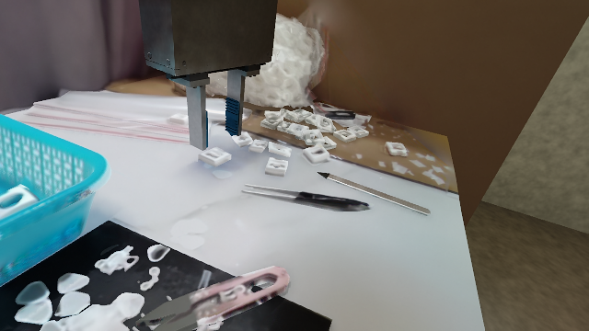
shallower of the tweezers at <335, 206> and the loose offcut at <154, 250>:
the loose offcut
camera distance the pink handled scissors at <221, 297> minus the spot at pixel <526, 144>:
-58.8 inches
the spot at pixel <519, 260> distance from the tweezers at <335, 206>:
63.8 inches
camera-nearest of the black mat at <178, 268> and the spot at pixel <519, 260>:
the black mat at <178, 268>
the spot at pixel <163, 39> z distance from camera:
10.0 inches
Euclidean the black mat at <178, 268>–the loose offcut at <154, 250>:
1.1 inches
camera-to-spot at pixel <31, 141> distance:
9.9 inches
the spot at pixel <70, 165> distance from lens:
9.6 inches
